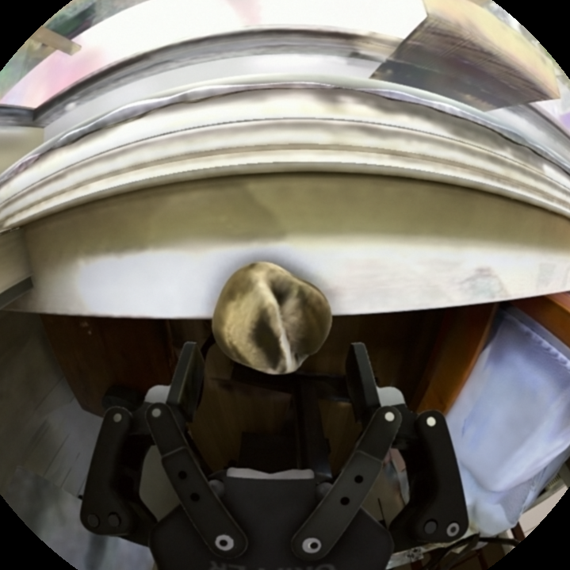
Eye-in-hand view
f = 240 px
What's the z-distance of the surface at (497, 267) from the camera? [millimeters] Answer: 135
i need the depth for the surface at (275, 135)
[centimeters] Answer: 6.5
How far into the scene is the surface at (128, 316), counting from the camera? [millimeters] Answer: 144
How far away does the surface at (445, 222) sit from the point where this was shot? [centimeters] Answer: 12.3
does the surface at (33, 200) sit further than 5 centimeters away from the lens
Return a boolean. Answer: true
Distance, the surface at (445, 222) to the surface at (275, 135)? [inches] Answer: 4.6
